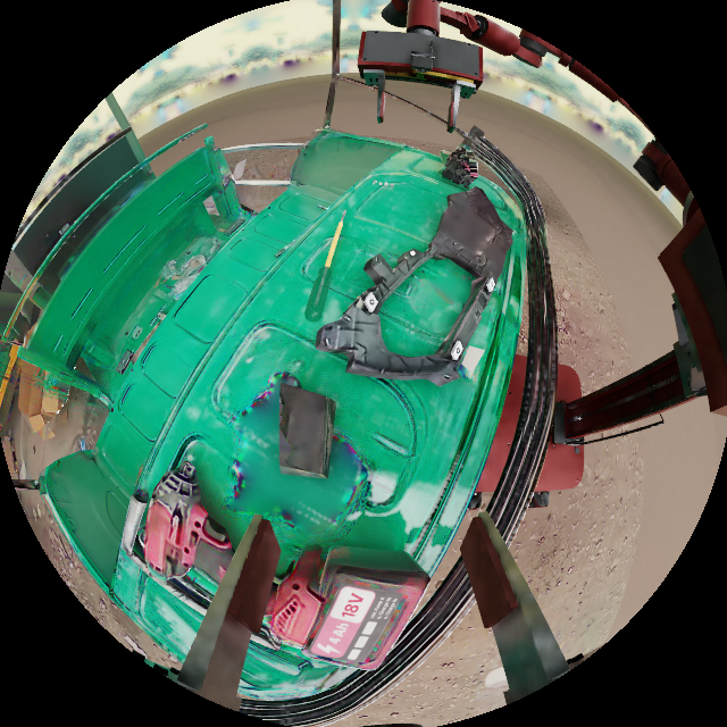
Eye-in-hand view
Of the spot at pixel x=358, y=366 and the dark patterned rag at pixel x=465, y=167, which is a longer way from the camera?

dark patterned rag at pixel x=465, y=167

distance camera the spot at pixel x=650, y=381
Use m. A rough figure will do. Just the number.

0.40

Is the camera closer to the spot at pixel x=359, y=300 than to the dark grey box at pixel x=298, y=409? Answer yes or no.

No

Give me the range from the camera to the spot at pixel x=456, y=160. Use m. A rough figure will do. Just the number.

0.44

